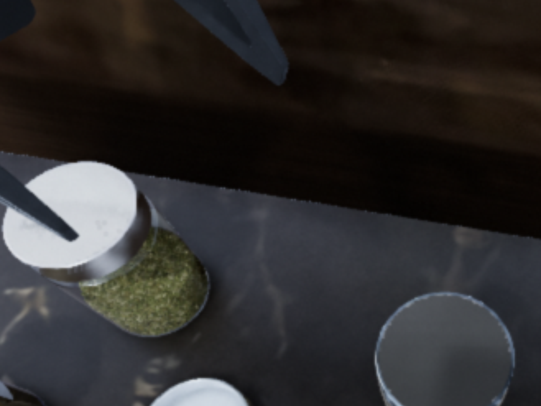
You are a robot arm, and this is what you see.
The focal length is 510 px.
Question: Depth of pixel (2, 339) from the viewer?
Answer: 47.8 cm

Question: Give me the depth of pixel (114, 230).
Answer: 36.1 cm

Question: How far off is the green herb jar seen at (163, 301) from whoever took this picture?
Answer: 40.7 cm

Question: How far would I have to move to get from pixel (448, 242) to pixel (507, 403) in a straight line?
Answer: 14.8 cm

